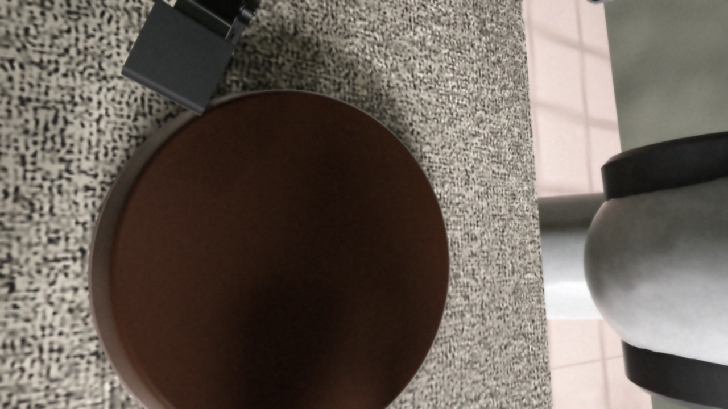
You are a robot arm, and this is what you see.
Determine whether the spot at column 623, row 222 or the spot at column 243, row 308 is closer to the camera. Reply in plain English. The spot at column 243, row 308 is nearer the lens.
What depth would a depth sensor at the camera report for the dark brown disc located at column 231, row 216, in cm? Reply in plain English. About 15.5 centimetres from the camera.
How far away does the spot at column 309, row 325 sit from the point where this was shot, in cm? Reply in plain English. I'd say 16.5 centimetres.
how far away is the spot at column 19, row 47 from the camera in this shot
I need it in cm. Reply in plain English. 14.8 centimetres from the camera.
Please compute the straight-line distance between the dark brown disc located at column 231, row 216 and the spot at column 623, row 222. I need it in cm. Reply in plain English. Somewhere around 22.7 centimetres.
